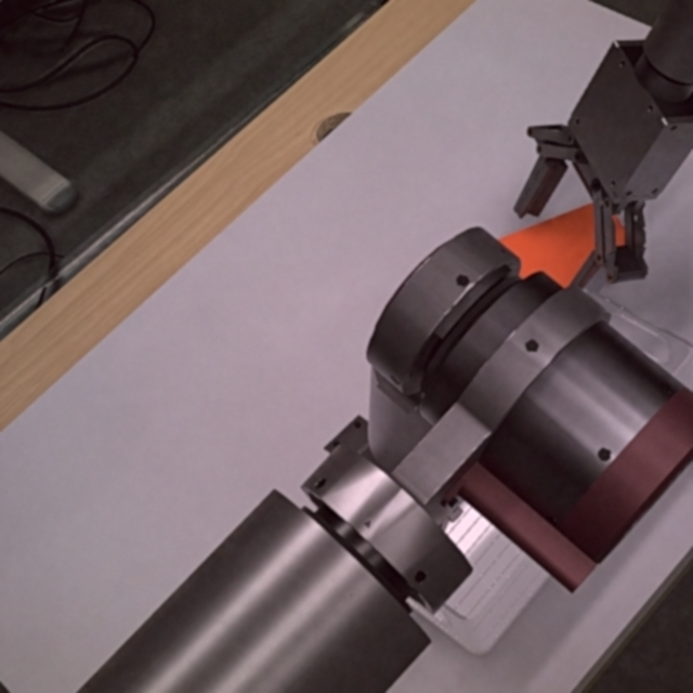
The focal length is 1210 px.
<question>I want to know how far the spot at (21, 392) is from the camera. Roughly is fine. Reply in plain English.</question>
<answer>Roughly 1.07 metres.</answer>
<question>Distance, the spot at (485, 18) to the spot at (94, 318)? Roughly is fine. Reply in plain English.</question>
<answer>Around 0.48 metres, point to point.</answer>
<question>which one closer to camera, the spot at (373, 364) or the spot at (2, 481)? Reply in plain English.</question>
<answer>That would be the spot at (373, 364).</answer>
<question>Is the spot at (11, 116) less than 1 metre from the camera? Reply YES or NO.</question>
<answer>NO.</answer>
<question>Tell me the distance from the viewpoint to the spot at (94, 318). Roughly is fine. Reply in plain English.</question>
<answer>The depth is 1.10 metres.</answer>
<question>What is the depth value of the spot at (485, 18)? Roughly is fine. Reply in plain English.</question>
<answer>1.18 metres, roughly.</answer>
<question>Is the spot at (300, 279) more distant from the camera than 1.6 metres? Reply YES or NO.</question>
<answer>NO.</answer>
